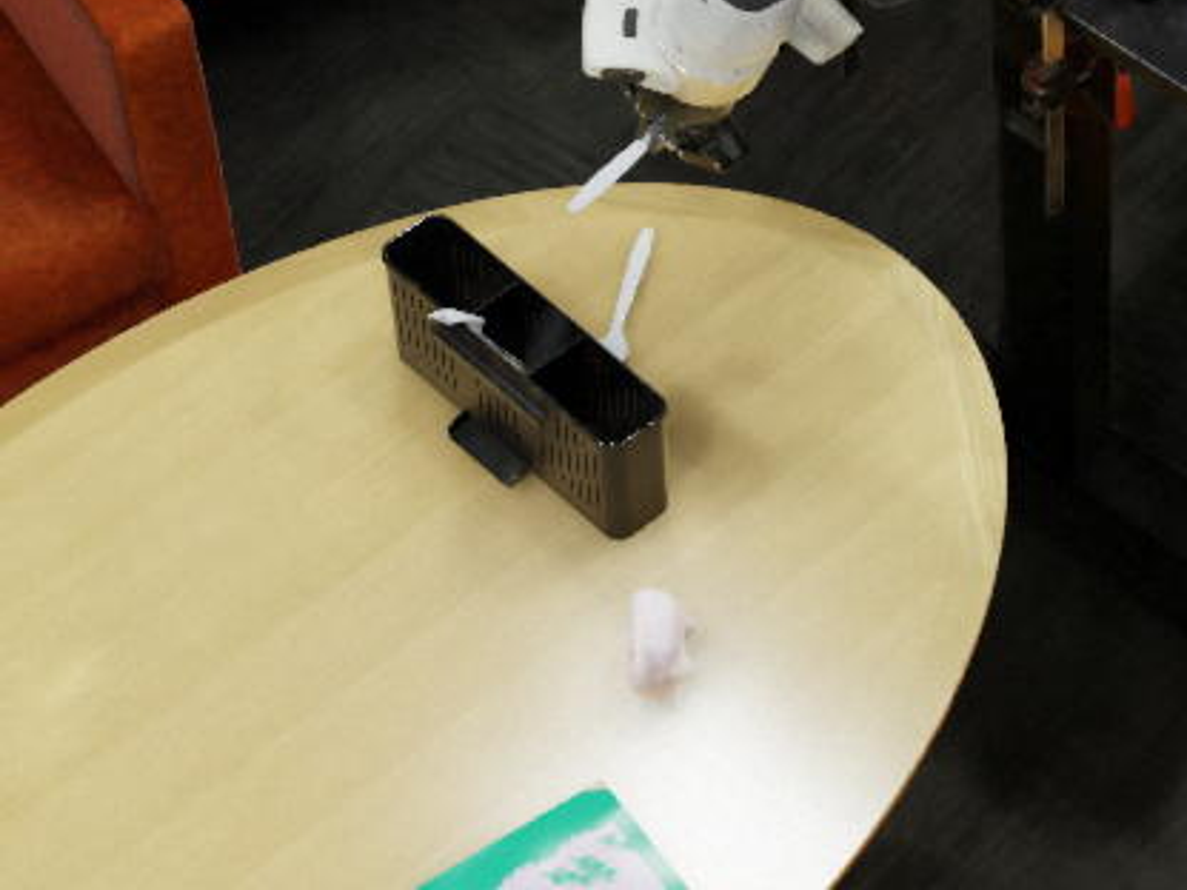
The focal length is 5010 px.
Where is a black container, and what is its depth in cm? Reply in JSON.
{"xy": [572, 435], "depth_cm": 355.8}
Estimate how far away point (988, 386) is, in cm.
369.3
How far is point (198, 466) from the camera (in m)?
3.667
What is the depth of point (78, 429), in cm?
369.2
